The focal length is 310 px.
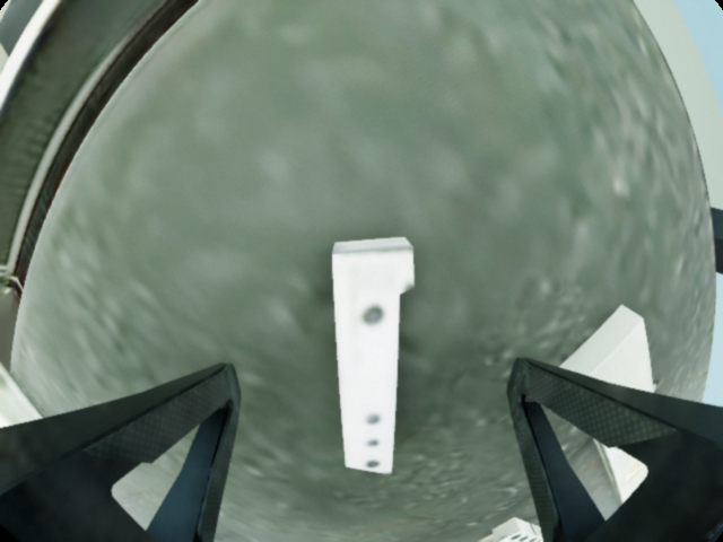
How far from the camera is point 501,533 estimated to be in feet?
0.470

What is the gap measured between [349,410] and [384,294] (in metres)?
0.040

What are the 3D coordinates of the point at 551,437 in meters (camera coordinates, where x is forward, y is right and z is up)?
(0.067, 0.054, -0.047)

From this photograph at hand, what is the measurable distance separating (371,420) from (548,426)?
0.055 meters

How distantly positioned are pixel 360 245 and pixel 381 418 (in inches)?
2.14

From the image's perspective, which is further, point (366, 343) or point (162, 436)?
point (366, 343)

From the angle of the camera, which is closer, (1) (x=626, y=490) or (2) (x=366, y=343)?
(2) (x=366, y=343)

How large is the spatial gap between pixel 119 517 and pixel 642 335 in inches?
6.47

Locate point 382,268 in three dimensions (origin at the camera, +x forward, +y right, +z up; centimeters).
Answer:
(7.4, 0.5, 0.1)

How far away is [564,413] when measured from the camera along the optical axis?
55mm

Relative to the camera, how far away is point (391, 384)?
0.278ft

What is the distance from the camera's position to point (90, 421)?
33mm

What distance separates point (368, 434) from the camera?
0.091 m

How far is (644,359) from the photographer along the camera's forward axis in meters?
0.089

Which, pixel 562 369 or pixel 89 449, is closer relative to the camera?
pixel 89 449

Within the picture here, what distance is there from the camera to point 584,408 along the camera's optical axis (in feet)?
0.159

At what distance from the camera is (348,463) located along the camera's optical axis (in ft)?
0.316
